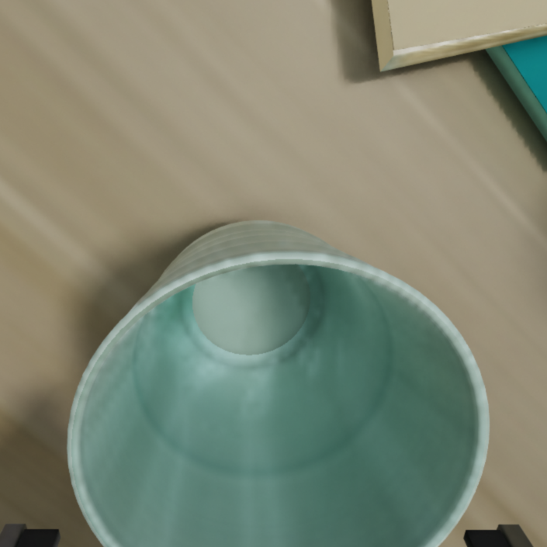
what's the real distance the mint green cup @ column 296, row 365 to pixel column 36, row 430
Report lengths in centimeters. Return JSON. -> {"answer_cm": 11.9}
What's the distance to pixel column 500, row 316 from the camera position (centimeters)? Return JSON. -> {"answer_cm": 21.4}
i need the depth for the mint green cup @ column 296, row 365
Report lengths in centimeters. Return JSON. -> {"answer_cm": 19.7}
How far does the camera sit from pixel column 320, row 50 (centimeters)? Return JSON. -> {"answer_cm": 18.2}
Under 40 cm from the camera, pixel column 79, row 96? Return JSON. -> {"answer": true}
How far do you reckon pixel column 500, row 316 is from pixel column 320, row 50 (centimeters)? Return JSON. -> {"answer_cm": 13.1}
